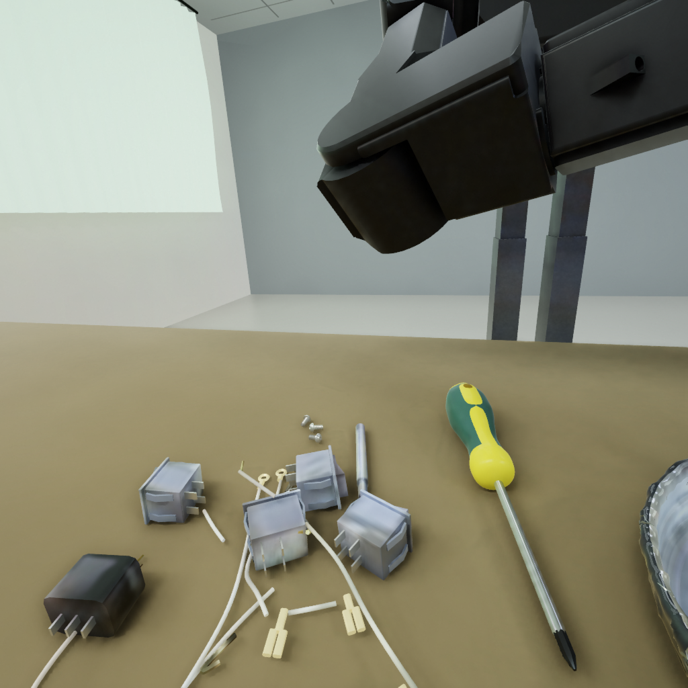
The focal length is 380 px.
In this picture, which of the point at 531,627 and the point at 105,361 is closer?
the point at 531,627

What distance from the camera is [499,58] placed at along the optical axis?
0.716ft

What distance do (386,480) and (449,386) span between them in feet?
0.505

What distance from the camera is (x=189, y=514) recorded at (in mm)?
225

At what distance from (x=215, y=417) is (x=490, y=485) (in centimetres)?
23.0

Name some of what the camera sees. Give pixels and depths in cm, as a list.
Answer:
- long silver metal rod (363, 481): 23.3 cm
- grey block (375, 525): 18.0 cm
- black switch (91, 604): 15.3 cm
- white wires (204, 668): 14.1 cm

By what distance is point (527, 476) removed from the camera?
240mm

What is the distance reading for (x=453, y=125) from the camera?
0.247 metres

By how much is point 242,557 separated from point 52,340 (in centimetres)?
60.0

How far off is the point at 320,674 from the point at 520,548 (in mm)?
102

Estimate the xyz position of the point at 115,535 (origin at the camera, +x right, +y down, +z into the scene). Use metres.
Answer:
(-0.127, 0.107, 0.212)

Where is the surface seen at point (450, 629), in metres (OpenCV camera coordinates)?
(0.043, 0.116, 0.155)

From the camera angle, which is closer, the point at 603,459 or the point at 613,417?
the point at 603,459

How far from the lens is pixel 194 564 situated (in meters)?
0.191

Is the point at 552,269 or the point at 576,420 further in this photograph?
the point at 552,269

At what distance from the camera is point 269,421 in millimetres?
324

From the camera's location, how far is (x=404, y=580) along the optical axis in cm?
17.7

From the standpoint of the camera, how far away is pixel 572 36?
0.763ft
